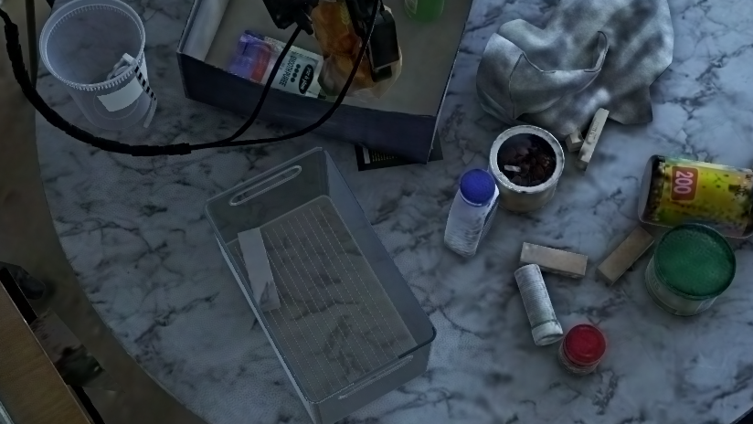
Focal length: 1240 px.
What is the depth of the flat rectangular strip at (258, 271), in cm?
146.4
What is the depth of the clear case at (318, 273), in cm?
133.8
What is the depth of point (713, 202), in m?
1.391
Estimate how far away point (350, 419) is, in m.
1.358
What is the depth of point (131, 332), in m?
1.396
